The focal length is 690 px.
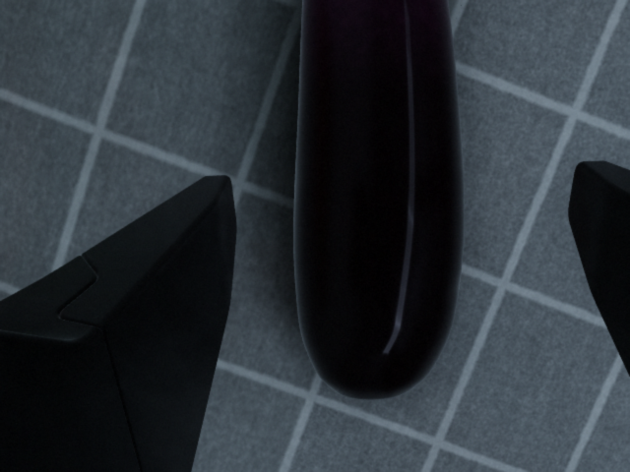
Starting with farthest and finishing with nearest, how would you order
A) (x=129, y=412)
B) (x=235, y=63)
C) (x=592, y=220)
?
(x=235, y=63)
(x=592, y=220)
(x=129, y=412)

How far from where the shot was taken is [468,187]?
7.05 inches

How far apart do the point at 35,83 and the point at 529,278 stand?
13.7cm

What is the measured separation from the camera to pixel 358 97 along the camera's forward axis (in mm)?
140

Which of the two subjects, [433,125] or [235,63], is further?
[235,63]

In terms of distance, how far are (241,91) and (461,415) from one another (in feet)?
0.344

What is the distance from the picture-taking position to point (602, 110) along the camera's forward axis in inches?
6.91

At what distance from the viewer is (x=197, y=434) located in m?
0.092

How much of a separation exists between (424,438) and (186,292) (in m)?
0.124

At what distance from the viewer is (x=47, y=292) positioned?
0.070 meters

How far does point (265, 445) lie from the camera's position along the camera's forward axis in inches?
7.49

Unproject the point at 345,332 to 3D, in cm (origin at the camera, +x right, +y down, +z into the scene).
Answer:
(0.6, 2.1, 14.7)

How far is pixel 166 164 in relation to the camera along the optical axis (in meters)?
0.177

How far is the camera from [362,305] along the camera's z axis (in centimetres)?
14.4

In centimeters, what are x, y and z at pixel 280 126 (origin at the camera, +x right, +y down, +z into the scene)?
(-0.9, -2.8, 17.7)

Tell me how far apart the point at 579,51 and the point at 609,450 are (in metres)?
0.108

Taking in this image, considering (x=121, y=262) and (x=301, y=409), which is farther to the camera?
(x=301, y=409)
